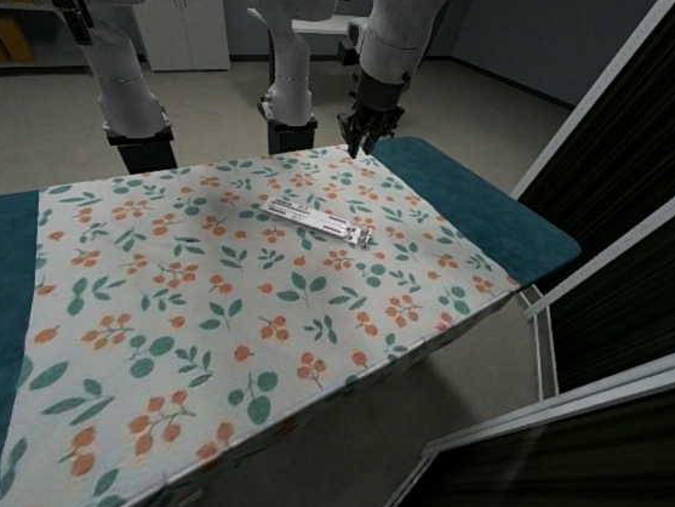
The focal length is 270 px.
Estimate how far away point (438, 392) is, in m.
1.17
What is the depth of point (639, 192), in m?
1.03
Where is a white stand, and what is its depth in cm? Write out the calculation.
Position in the image: (274, 206)
Edges: (264, 203), (368, 238)
Span in pixels = sqrt((368 - 264)**2 + (238 - 203)**2) = 110 px
Physical span ~ 27.1 cm
Depth = focal length * physical span / span in pixels = 270 * 27.1 / 110 = 66.5 cm
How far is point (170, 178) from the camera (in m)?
0.72
